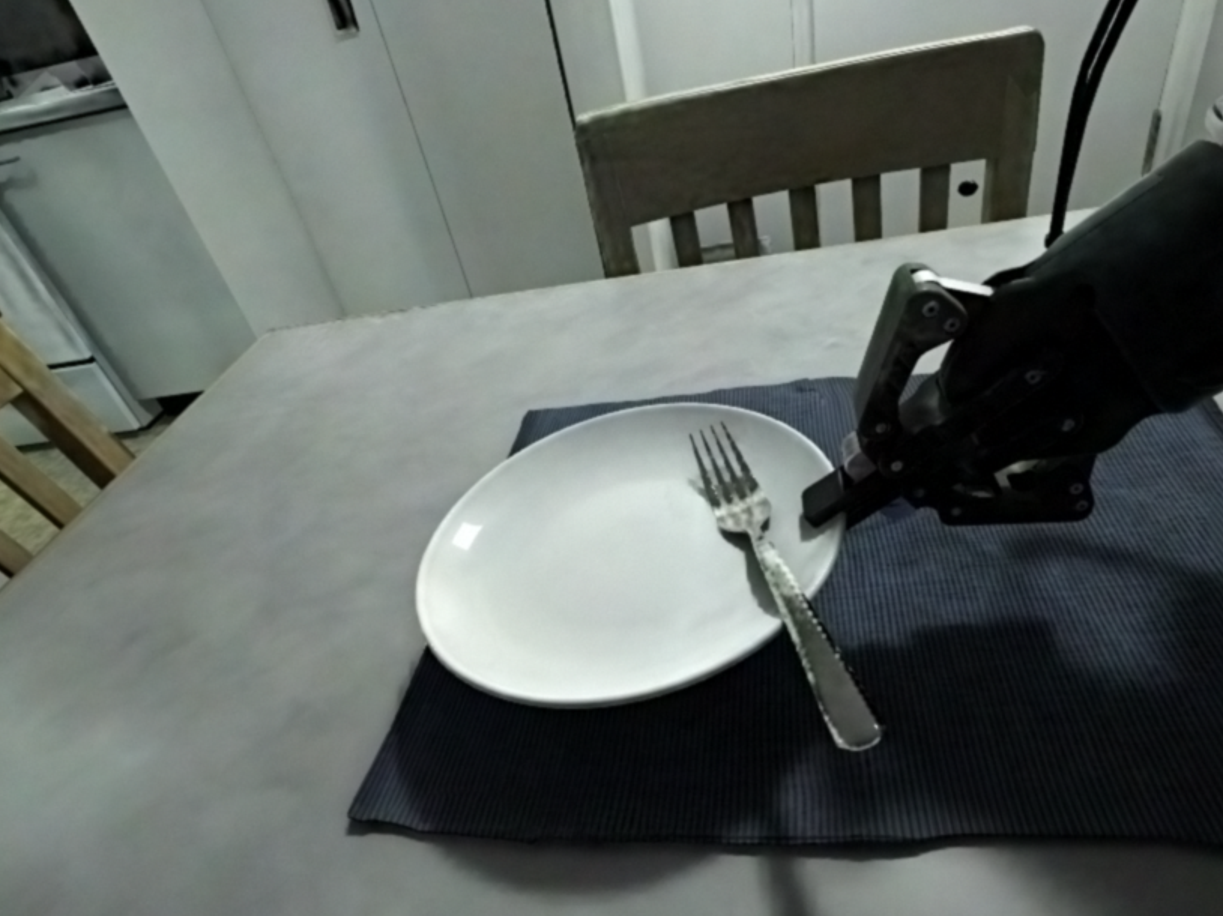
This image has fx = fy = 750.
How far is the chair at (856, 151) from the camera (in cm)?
69.2
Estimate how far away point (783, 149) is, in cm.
72.5
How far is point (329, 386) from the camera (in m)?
0.66
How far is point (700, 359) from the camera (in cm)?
57.5
